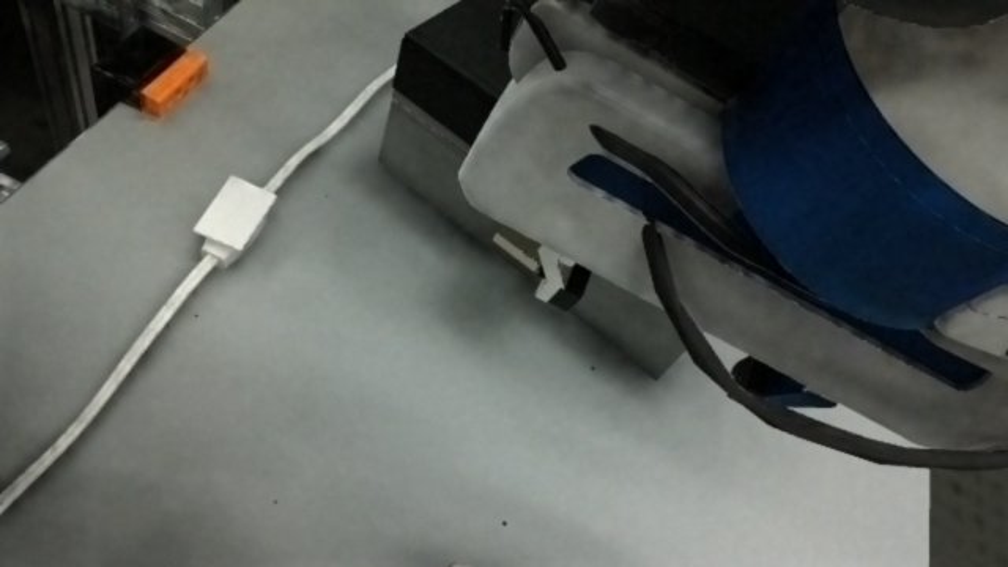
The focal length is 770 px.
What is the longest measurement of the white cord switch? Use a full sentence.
The length of the white cord switch is about 5.1 centimetres.
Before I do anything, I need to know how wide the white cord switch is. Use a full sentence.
Edge to edge, the white cord switch spans 3.3 centimetres.
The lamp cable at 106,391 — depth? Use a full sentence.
In this image, the depth of the lamp cable at 106,391 is roughly 40.3 centimetres.
